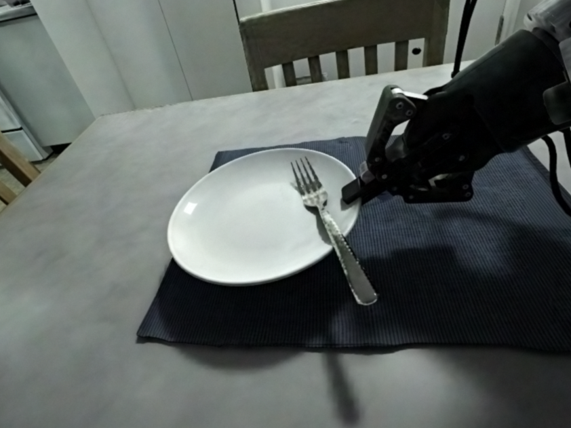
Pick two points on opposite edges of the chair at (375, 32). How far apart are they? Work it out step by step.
Physical size ≈ 42.1 cm
Endpoints: (245, 56), (448, 19)
Size in pixels = √((448 - 245)² + (56 - 19)²) = 206 px
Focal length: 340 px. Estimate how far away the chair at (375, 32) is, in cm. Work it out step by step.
Depth = focal length × physical size / size in pixels = 340 × 42.1 / 206 = 69.5 cm
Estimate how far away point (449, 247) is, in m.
0.330
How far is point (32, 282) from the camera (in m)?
0.402
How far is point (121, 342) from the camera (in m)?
0.317
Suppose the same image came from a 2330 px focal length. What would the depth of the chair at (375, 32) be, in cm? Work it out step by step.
Depth = focal length × physical size / size in pixels = 2330 × 42.1 / 206 = 476.2 cm
